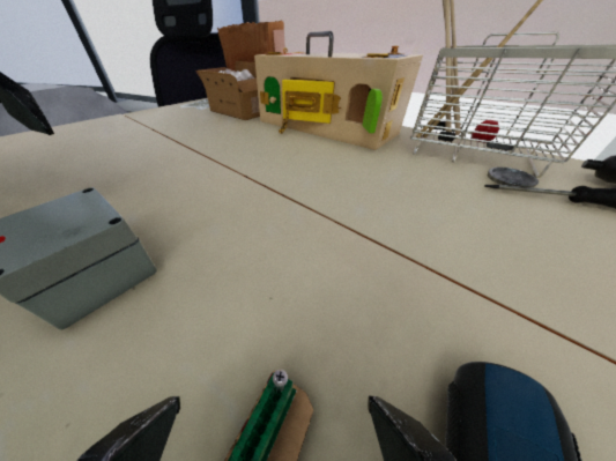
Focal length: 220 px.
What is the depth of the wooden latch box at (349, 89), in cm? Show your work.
Real size ~ 31.4 cm
Endpoints: (256, 73), (408, 100)
Size in pixels = sqrt((408 - 256)**2 + (100 - 73)**2) = 154 px
Depth = focal length * real size / size in pixels = 220 * 31.4 / 154 = 44.9 cm
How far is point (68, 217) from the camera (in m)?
0.165
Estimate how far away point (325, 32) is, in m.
0.367
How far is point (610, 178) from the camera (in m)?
0.282
